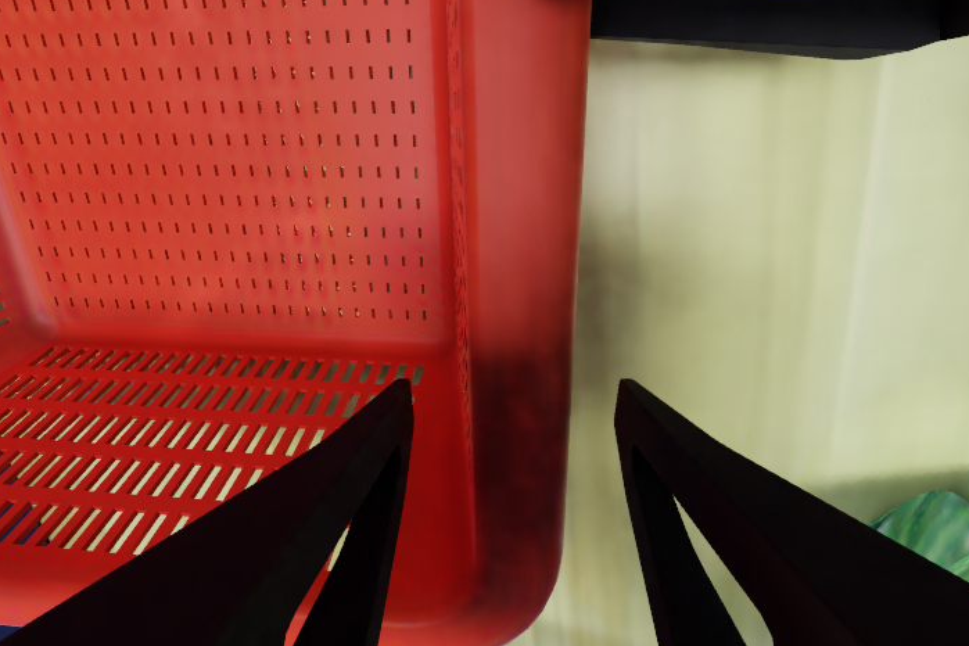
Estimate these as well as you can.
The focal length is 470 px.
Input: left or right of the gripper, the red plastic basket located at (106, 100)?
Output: left
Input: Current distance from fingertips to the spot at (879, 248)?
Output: roughly 16.1 cm
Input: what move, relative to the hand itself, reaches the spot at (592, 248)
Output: right 3.3 cm; up 0.0 cm; forward 8.7 cm
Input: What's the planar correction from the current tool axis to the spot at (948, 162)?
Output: right 15.6 cm; up 3.6 cm
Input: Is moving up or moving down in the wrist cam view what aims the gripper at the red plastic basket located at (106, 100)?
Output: up
